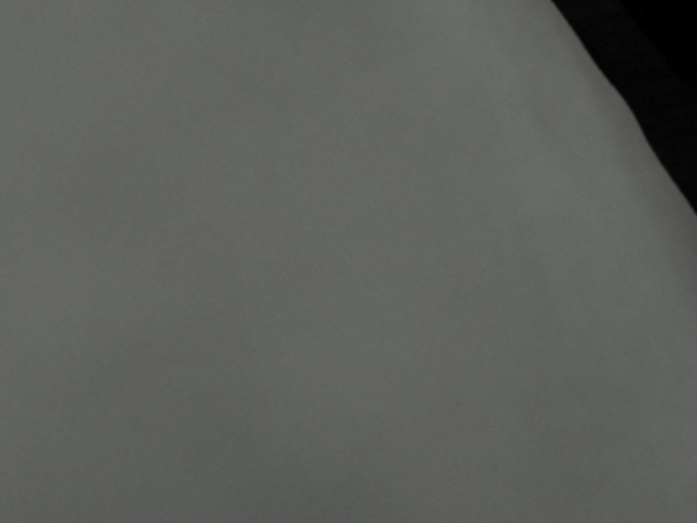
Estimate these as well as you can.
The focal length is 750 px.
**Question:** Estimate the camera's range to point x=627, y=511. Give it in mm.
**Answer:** 211 millimetres

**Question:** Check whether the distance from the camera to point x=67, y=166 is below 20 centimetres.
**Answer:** no

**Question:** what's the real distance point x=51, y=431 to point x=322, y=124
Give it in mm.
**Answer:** 140 millimetres

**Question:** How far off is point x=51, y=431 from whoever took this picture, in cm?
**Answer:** 20.7 centimetres

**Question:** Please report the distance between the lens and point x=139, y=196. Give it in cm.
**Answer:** 24.5 centimetres

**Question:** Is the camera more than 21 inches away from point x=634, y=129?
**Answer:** no

